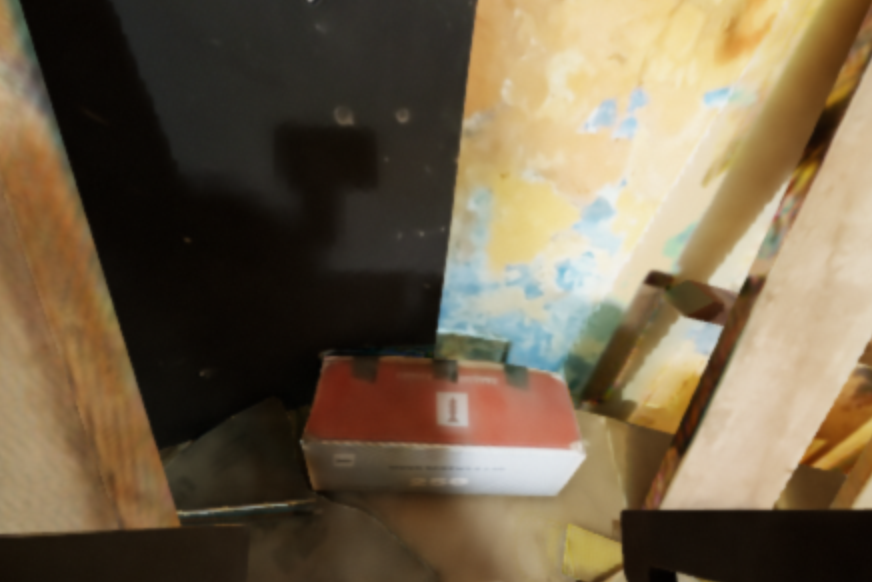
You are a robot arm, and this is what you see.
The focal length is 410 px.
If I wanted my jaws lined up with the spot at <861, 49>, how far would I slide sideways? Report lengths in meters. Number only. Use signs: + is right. +0.20
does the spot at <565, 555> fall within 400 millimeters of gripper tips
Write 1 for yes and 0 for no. 1
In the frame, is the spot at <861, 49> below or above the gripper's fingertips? above
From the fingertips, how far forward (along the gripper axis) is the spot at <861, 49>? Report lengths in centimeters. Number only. 7
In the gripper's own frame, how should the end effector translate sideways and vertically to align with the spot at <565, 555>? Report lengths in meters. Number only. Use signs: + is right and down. [+0.08, +0.10]
